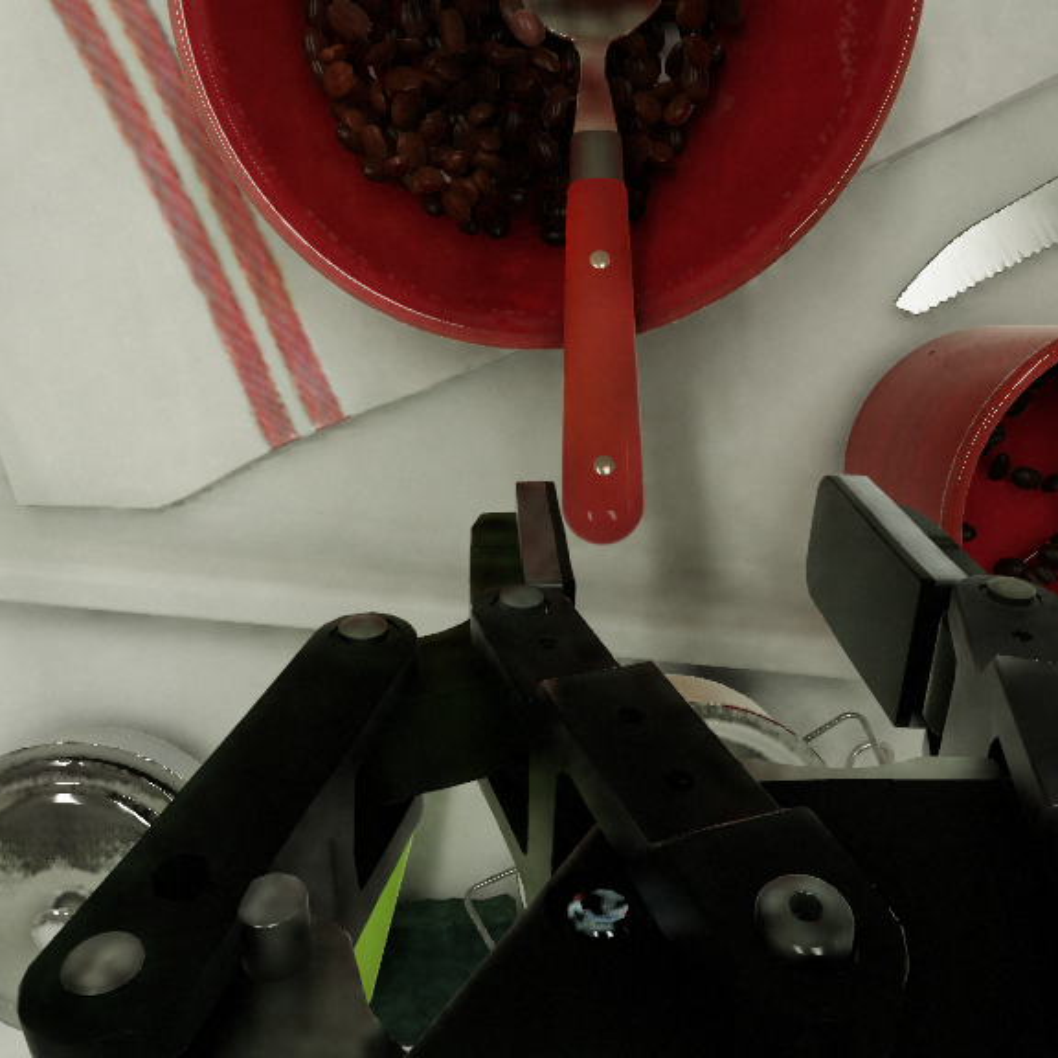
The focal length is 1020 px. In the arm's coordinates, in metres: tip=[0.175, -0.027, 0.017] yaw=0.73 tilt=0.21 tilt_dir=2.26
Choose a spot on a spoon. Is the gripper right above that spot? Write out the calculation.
Spoon: pixel (618, 482)
Where the gripper would land: (630, 481)
Offset right in the image ≈ -0.003 m
Offset up in the image ≈ 0.000 m
Image right, in the arm's axes = (cos(yaw), sin(yaw)) = (cos(0.73), sin(0.73)) = (0.745, 0.667)
Image up, in the arm's axes = (-sin(yaw), cos(yaw)) = (-0.667, 0.745)
Move = offset right · image right + offset up · image up = -0.003 · (0.745, 0.667) + 0.000 · (-0.667, 0.745) = (-0.002, -0.002) m
Target = tip + move = (0.175, -0.027) + (-0.002, -0.002) = (0.173, -0.029) m
Length of the move = √((-0.002)² + (-0.002)²) = 0.003 m
Lined up (within 0.02 m)? 0.003 < 0.02, so yes
